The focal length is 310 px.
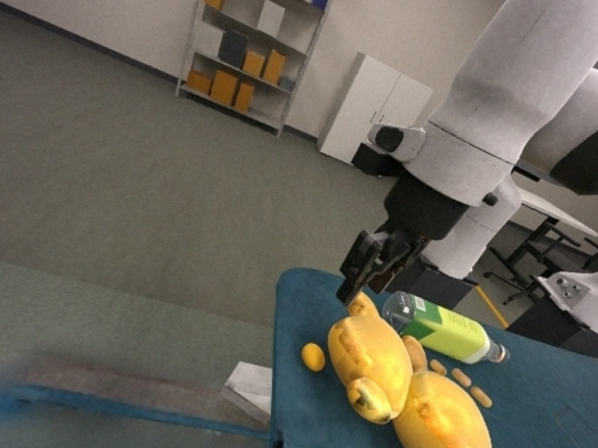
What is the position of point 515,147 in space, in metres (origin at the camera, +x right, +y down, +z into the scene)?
(0.181, -0.064, 0.253)

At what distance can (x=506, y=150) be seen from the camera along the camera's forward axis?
9.88 inches

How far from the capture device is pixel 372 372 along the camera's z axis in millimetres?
313

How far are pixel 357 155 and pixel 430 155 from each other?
3.09 inches

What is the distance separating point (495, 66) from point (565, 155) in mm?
120

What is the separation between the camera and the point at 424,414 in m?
0.297

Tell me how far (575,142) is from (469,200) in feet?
0.347

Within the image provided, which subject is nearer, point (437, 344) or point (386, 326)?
point (386, 326)

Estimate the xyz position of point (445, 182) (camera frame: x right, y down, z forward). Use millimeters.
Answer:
(130, -37, 269)

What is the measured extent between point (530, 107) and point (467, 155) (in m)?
0.052

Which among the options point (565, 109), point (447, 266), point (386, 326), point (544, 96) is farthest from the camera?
point (447, 266)

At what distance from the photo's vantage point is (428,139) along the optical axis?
27.6 centimetres

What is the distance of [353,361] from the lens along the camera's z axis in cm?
32.1

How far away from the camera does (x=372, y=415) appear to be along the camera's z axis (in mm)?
295

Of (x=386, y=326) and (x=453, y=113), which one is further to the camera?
(x=386, y=326)

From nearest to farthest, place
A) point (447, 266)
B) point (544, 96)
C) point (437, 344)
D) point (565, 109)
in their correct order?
point (544, 96) → point (565, 109) → point (437, 344) → point (447, 266)

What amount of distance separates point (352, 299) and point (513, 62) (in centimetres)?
26.1

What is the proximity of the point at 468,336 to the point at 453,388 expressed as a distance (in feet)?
0.605

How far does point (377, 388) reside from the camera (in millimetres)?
304

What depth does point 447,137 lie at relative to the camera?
0.860ft

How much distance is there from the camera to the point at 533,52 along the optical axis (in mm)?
219

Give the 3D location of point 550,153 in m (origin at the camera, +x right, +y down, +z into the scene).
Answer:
(0.241, -0.067, 0.290)

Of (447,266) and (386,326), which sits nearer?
(386,326)
